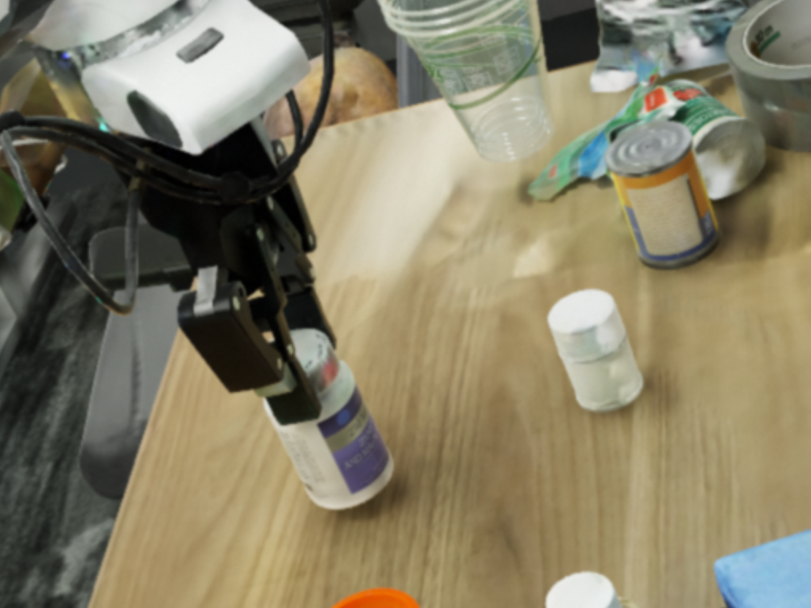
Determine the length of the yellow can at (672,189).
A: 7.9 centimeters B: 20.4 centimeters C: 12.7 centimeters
A
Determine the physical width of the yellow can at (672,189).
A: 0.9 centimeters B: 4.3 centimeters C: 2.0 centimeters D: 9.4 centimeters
B
